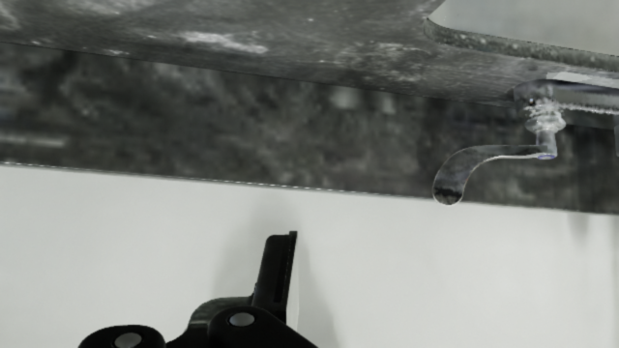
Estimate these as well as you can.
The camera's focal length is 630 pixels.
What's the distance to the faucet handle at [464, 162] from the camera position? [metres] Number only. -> 0.577
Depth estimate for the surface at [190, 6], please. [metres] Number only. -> 0.443
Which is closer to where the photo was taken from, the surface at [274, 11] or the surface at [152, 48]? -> surface at [274, 11]
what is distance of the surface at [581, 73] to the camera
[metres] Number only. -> 0.544
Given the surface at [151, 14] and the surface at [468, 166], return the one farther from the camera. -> surface at [468, 166]
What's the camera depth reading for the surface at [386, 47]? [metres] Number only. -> 0.503
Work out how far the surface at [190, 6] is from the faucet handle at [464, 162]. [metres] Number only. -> 0.283
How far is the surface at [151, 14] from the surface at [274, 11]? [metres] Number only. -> 0.091
